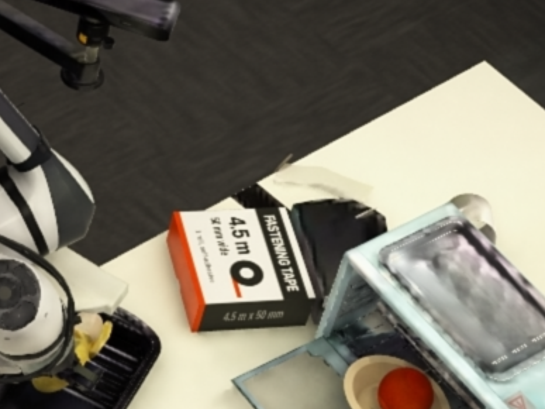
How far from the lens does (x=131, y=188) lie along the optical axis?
3377 millimetres

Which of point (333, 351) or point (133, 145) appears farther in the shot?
point (133, 145)

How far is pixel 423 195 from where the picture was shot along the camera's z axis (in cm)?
241.6

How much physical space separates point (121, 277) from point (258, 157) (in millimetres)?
1361

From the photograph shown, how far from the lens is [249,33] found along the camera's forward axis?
379.3 centimetres

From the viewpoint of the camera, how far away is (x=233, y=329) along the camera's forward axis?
2160 mm

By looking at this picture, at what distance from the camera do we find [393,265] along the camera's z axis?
202.5 cm

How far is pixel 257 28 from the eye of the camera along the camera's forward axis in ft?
12.498

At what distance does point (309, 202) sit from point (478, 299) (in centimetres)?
34.8

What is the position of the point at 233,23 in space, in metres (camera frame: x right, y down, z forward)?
(-0.089, -0.411, 3.804)

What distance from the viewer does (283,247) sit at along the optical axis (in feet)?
7.225

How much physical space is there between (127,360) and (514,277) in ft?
1.617

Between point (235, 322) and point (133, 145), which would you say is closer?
point (235, 322)

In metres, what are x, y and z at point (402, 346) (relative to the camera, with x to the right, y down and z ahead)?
(0.168, 0.183, 2.149)

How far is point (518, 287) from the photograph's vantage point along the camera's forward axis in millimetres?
2038

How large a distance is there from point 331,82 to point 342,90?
0.110ft

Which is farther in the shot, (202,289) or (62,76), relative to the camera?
(202,289)

